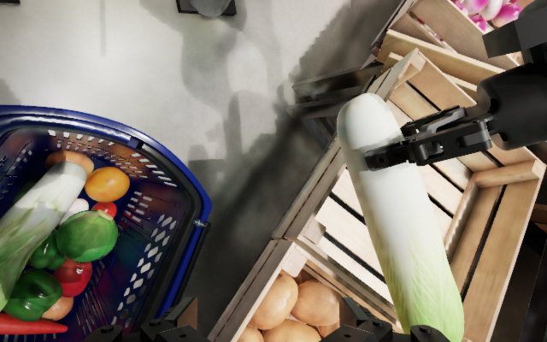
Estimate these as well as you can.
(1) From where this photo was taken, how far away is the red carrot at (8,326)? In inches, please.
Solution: about 20.7 inches
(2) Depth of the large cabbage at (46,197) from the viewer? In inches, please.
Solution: about 20.3 inches
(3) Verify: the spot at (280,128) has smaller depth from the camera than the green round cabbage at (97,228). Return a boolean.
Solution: false
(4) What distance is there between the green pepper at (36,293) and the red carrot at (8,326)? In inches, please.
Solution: about 2.7 inches
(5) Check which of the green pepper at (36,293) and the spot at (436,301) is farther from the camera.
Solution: the green pepper at (36,293)
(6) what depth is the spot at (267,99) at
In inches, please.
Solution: about 38.3 inches
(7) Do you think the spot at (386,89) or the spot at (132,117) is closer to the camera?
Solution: the spot at (386,89)
